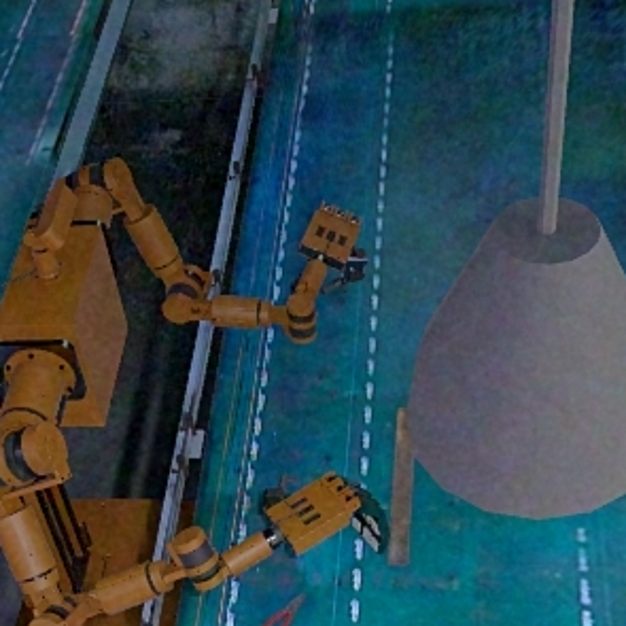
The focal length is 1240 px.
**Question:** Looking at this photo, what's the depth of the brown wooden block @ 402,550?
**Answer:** 2.52 m

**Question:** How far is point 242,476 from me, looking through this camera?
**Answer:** 2.74 m

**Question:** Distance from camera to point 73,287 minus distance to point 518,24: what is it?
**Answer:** -1.55 m

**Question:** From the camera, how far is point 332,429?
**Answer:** 2.82 m

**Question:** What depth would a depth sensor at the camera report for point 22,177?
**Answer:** 3.64 m

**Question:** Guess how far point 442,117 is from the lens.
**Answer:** 3.66 m

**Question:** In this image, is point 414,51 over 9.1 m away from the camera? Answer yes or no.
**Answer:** no

